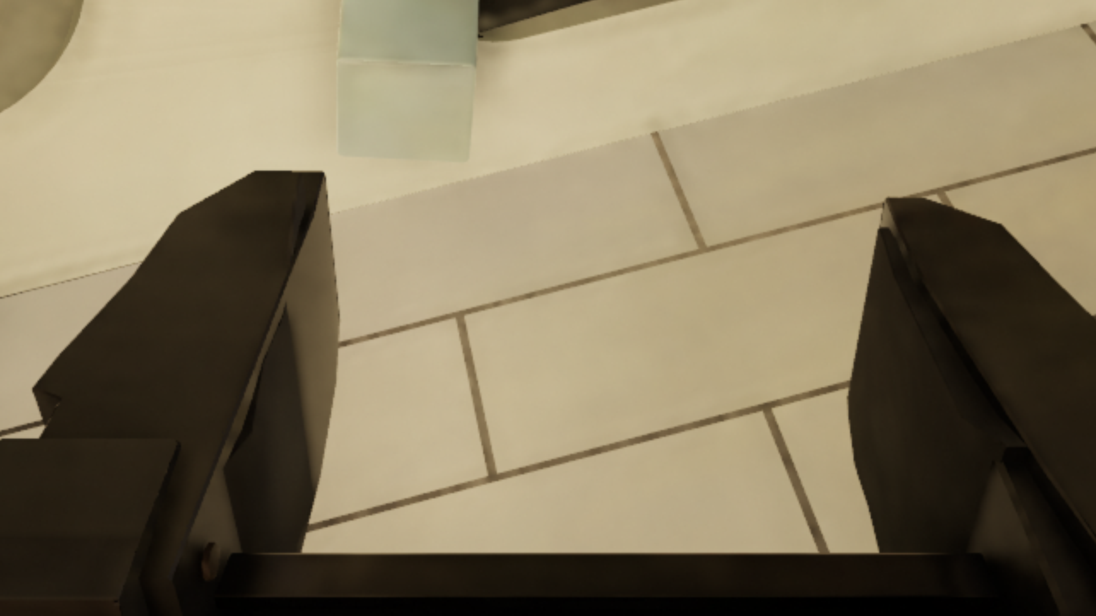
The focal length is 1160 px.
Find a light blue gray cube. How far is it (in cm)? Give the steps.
Pixel: (425, 36)
Edges: (336, 61), (475, 69)
Span in the image = sqrt((475 - 336)^2 + (69 - 61)^2) = 139 px
True span: about 2.3 cm
Depth = focal length * true span / span in the image = 1160 * 2.3 / 139 = 19.2 cm
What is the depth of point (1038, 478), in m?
0.08
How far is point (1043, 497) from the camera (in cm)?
7.6
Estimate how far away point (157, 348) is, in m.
0.09
